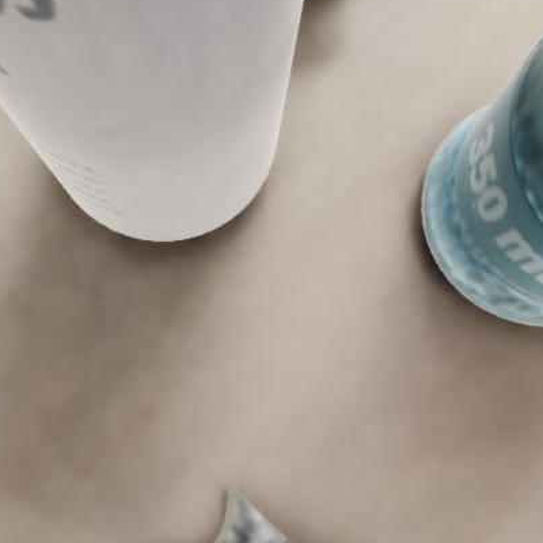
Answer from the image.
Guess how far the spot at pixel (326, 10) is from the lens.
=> 187 mm.
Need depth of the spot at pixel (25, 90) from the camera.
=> 81 mm.
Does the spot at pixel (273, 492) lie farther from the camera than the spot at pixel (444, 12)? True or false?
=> False.
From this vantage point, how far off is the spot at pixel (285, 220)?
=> 174 mm.
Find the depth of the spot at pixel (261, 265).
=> 170 mm.
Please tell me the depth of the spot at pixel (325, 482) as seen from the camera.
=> 161 mm.
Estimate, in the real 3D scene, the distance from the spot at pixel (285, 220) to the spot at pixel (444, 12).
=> 86 mm.
